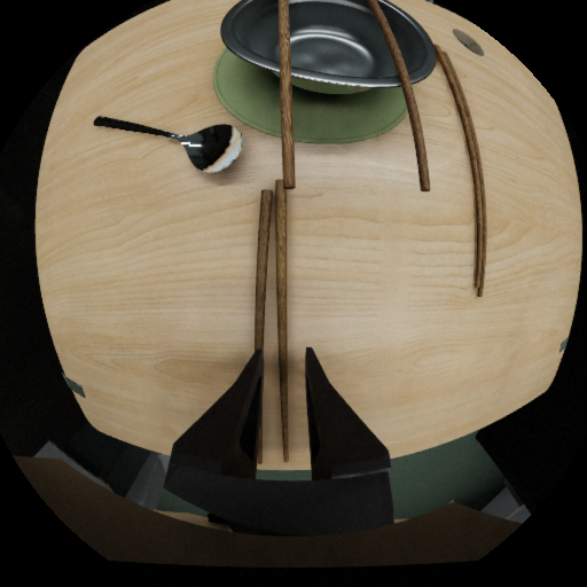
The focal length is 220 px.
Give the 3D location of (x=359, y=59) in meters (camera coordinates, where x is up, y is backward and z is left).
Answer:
(0.185, -0.101, -0.052)

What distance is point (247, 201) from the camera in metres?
0.137

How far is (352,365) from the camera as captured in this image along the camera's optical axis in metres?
0.163

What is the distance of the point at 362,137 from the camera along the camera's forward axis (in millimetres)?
123

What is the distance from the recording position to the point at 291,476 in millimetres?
1084

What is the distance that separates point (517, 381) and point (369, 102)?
364mm

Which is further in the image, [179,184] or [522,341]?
[522,341]

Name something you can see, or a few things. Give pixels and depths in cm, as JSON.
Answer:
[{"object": "brown wooden chopstick", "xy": [283, 70], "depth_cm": 6.6}, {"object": "metal spoon", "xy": [217, 143], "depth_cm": 12.2}]

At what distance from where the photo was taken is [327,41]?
0.097 m

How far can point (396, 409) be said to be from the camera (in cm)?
17.5

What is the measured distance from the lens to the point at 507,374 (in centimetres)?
17.2

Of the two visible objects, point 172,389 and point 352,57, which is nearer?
point 352,57

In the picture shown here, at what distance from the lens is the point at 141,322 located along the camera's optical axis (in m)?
0.157

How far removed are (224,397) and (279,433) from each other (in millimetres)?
134

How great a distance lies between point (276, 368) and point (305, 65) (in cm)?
23.5

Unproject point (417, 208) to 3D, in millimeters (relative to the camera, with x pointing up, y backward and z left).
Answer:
(61, -136, -90)

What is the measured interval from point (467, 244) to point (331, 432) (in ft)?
0.568
